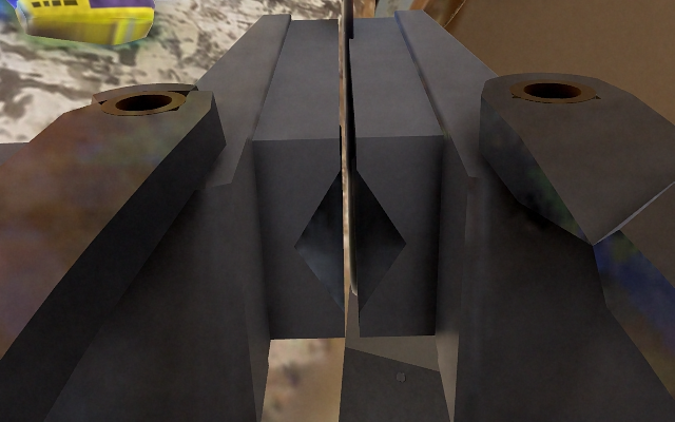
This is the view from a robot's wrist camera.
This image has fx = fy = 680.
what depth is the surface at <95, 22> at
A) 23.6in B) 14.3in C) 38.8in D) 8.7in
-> D) 8.7in
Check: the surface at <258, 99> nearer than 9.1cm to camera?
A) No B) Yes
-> B) Yes
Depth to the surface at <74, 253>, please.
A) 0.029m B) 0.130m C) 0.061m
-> A) 0.029m
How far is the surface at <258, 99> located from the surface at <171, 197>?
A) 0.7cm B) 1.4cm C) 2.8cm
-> C) 2.8cm
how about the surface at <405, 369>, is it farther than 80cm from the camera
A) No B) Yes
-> A) No
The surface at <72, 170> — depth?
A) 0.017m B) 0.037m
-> B) 0.037m
